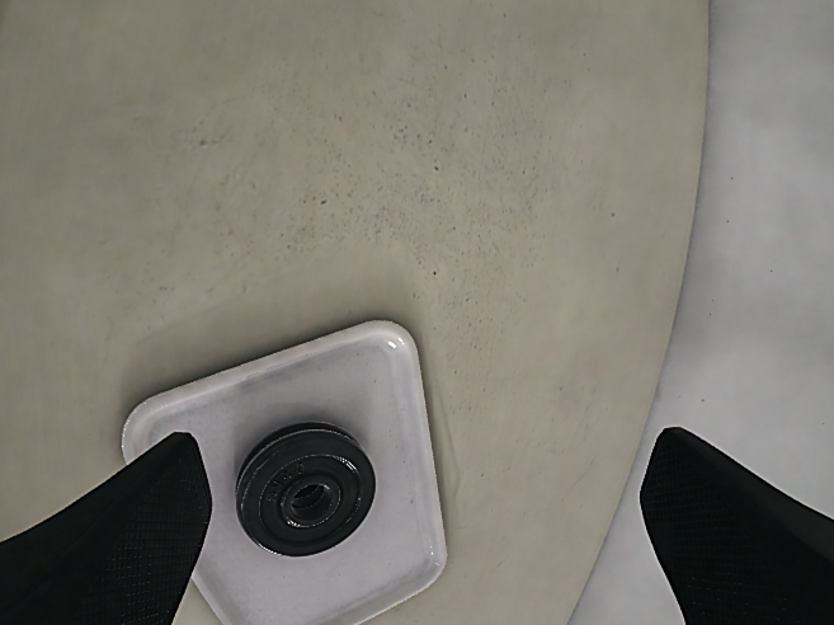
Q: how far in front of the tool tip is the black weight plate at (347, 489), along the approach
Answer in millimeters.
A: Approximately 154 mm
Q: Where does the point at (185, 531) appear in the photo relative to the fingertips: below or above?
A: Below
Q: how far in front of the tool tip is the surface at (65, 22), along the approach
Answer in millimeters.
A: Approximately 134 mm
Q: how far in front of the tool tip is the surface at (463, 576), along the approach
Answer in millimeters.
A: Approximately 230 mm
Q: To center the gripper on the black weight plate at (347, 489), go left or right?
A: Left
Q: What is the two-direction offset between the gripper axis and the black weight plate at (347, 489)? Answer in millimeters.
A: Left by 46 mm, then down by 144 mm
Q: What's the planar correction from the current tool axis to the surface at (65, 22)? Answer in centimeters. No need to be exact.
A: Left by 18 cm, then up by 15 cm
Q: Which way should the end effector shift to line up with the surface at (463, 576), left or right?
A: Right
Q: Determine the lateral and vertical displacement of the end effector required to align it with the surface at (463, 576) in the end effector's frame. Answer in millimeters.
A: Right by 48 mm, then down by 334 mm
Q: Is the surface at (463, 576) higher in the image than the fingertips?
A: No
